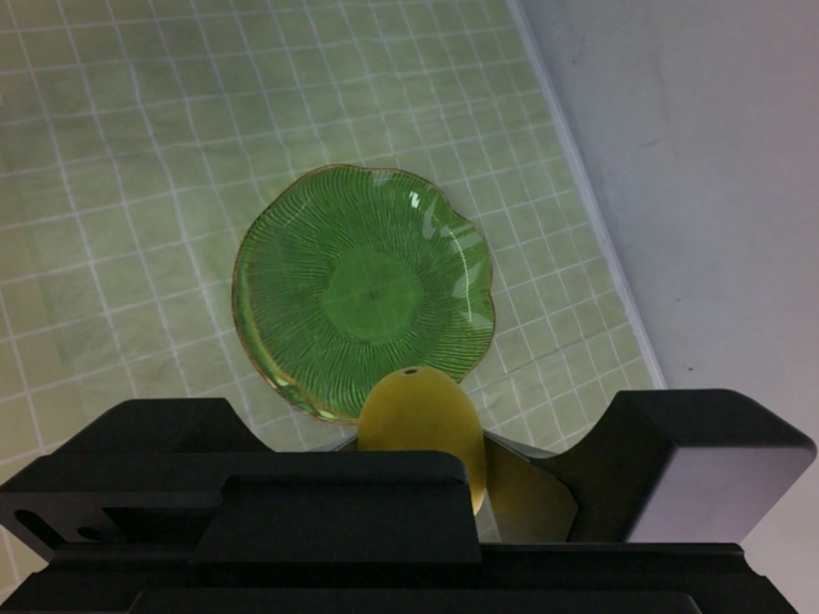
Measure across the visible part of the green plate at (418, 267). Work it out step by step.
True span ~ 23.7 cm
Edges: (237, 336), (484, 237)
Span in the image = sqrt((484 - 237)**2 + (336 - 237)**2) = 266 px
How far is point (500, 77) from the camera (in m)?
0.34
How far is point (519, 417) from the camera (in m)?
0.30
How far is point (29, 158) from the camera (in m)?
0.24
